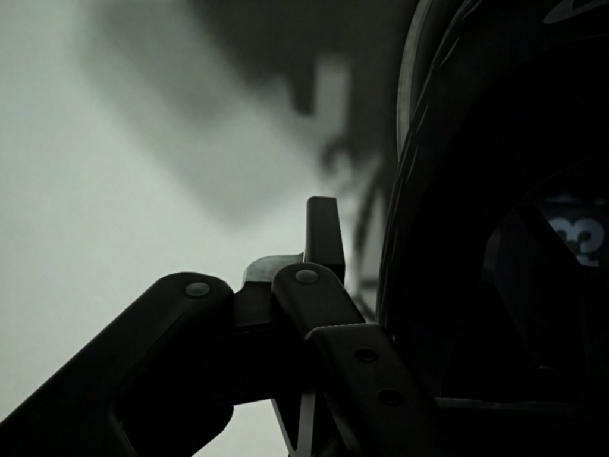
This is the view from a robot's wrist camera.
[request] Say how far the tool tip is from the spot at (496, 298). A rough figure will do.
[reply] 5 cm.
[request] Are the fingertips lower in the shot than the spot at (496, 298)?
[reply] No.
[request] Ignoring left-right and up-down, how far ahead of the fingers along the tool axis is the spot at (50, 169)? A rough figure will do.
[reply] 8 cm.
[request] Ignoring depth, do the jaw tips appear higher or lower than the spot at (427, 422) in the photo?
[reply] Higher.
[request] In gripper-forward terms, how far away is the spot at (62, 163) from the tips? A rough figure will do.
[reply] 8 cm.
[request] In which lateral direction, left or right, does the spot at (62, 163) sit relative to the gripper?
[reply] Left.
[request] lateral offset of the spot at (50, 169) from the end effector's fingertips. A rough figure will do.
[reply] Left: 12 cm.
